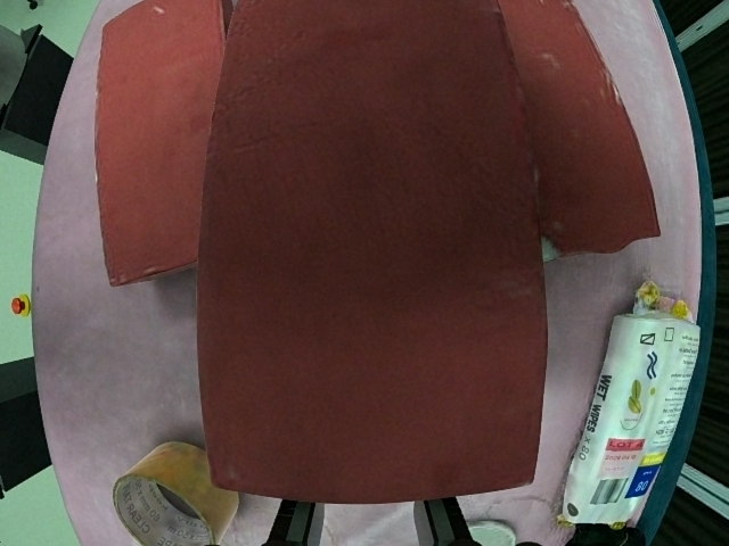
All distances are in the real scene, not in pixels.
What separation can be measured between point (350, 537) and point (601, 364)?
0.837 ft

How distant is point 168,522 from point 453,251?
31.4 centimetres

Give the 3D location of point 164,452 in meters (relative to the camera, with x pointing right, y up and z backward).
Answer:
(-0.153, -0.138, -0.214)

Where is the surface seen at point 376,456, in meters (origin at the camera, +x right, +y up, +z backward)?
(0.004, -0.058, -0.100)

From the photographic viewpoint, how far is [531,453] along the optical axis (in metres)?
0.099

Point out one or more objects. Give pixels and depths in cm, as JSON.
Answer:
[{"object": "red brick", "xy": [401, 148], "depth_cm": 10.8}]

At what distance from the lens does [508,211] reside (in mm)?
106

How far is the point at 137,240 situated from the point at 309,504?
181 millimetres

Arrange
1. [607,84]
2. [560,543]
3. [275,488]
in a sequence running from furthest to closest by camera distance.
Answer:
1. [560,543]
2. [607,84]
3. [275,488]

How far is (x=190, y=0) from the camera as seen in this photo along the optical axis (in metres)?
0.190

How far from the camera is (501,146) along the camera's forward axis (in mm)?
108

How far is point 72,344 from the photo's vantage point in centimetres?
23.6

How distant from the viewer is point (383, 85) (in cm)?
11.0

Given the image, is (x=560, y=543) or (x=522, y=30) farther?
(x=560, y=543)

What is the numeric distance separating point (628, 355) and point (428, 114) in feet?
0.755

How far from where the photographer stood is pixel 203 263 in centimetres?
10.5

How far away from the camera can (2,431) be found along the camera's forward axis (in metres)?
0.260

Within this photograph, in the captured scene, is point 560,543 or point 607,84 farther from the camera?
point 560,543
